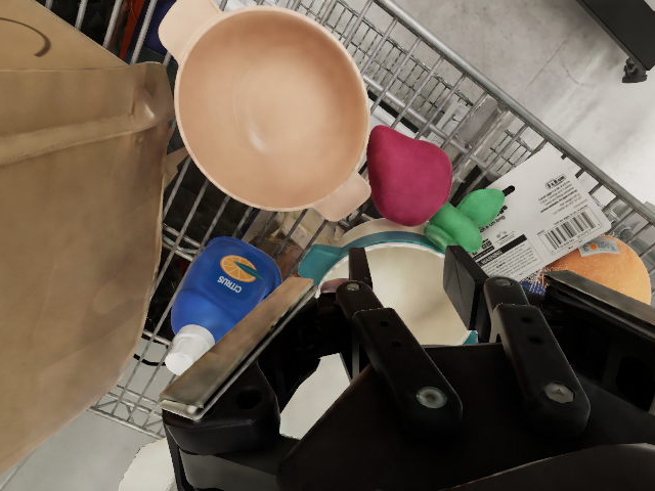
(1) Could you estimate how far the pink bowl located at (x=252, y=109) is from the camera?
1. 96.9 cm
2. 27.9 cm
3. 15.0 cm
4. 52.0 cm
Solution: 2
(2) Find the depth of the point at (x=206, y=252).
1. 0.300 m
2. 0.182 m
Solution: 1
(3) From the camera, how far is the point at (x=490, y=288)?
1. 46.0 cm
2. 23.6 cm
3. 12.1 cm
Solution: 3
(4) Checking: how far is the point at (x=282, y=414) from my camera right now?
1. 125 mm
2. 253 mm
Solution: 2
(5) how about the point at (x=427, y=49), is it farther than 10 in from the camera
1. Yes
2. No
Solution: 1
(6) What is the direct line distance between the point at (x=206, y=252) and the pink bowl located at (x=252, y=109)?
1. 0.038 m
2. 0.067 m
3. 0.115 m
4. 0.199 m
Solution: 3
